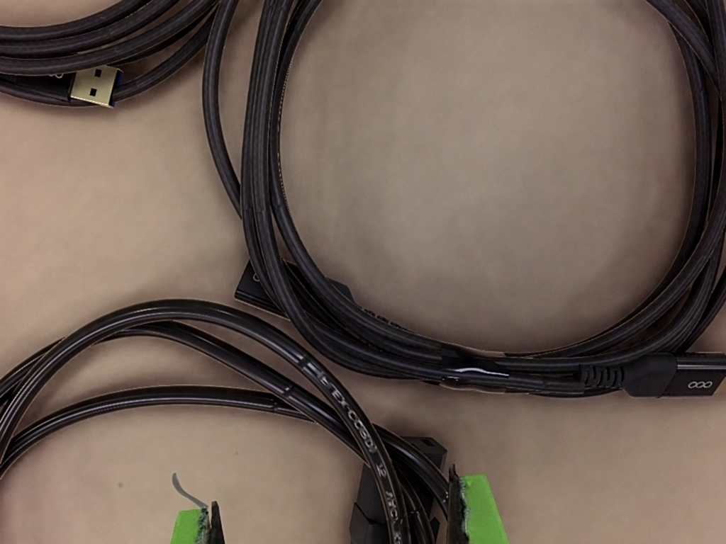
Q: Of point column 432, row 429 and the black power cable at pixel column 399, row 496, which lies nearer to the camera?
A: black power cable at pixel column 399, row 496
Q: the depth at point column 590, row 462? Give it in inches.
A: 9.1
Q: how about the black coiled cable at pixel column 29, row 66, is it farther than 4in from the camera
A: Yes.
Q: How far are the black coiled cable at pixel column 29, row 66 and point column 590, row 462 from each other? Give it in inches.
A: 8.3
Q: is the camera less than 4.6in away from point column 396, row 150
A: No.
Q: Camera-to-point column 435, row 438 range? Give it in inches.
A: 9.1
